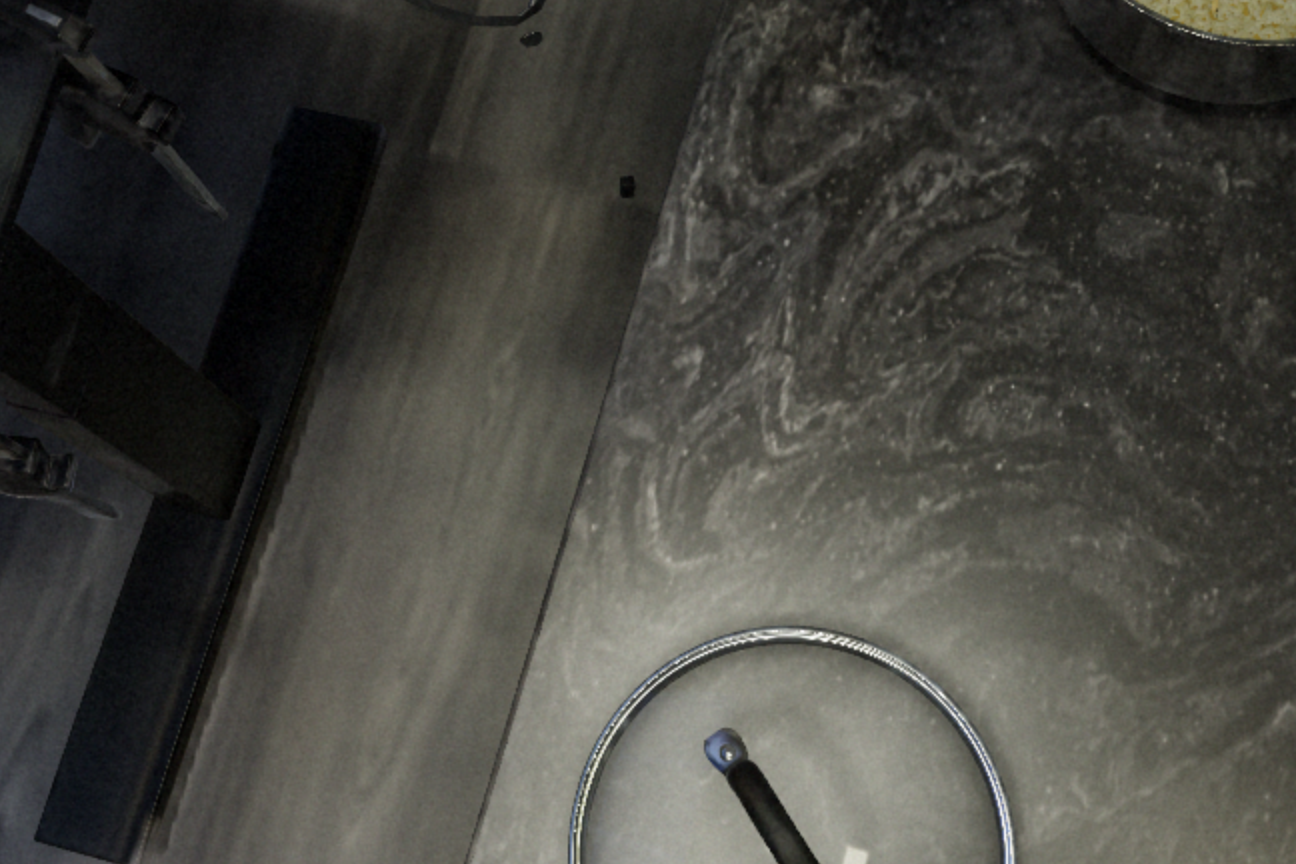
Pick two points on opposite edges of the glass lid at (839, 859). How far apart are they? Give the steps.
Physical span ≈ 16.7 cm
Edges: (568, 859), (1015, 859)
Apparent span = 1015 − 568 = 447 px
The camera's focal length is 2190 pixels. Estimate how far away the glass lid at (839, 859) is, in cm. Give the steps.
Distance = focal length × physical span / apparent span = 2190 × 16.7 / 447 = 81.8 cm
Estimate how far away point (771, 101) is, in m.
0.94
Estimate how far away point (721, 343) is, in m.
0.91
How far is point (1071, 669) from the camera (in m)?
0.85
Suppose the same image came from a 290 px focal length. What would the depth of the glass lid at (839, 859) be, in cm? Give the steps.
Distance = focal length × physical span / apparent span = 290 × 16.7 / 447 = 10.8 cm
